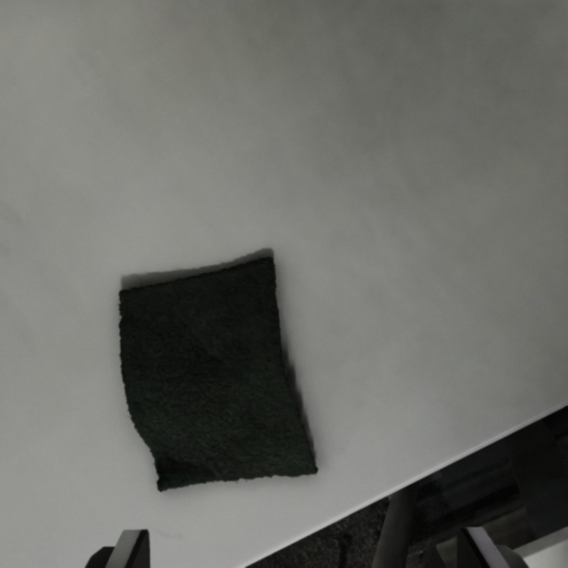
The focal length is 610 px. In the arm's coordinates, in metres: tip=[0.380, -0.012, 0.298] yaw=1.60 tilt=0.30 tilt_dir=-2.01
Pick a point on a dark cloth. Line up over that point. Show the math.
Dark cloth: at (190, 350)
Spot straight below the gripper: (384, 398)
Offset right in the image: about -0.125 m
Offset up in the image: about 0.030 m
Image right, in the arm's axes = (cos(yaw), sin(yaw)) = (cos(1.60), sin(1.60)) = (-0.029, 1.000)
Image up, in the arm's axes = (-sin(yaw), cos(yaw)) = (-1.000, -0.029)
Move = offset right * image right + offset up * image up = -0.125 * (-0.029, 1.000) + 0.030 * (-1.000, -0.029) = (-0.026, -0.126) m
New position = tip + move = (0.380, -0.012) + (-0.026, -0.126) = (0.354, -0.138) m
Distance to move = sqrt((-0.026)^2 + (-0.126)^2) = 0.129 m
Lined up already (within 0.02 m)? 0.129 >= 0.02, so no
